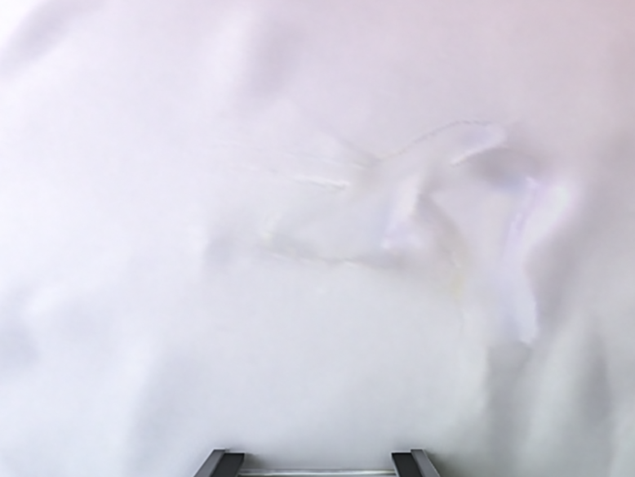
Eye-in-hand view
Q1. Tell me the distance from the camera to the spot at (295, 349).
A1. about 10.1 centimeters

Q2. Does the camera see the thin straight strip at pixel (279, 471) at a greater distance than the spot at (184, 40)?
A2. no

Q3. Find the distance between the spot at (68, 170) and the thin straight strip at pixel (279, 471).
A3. about 14.6 centimeters

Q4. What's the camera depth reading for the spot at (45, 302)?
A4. about 10.7 centimeters

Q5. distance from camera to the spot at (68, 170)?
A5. about 11.4 centimeters

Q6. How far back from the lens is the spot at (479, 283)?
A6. about 10.2 centimeters

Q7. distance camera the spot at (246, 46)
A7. about 11.9 centimeters

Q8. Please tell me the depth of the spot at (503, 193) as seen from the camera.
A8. about 10.6 centimeters

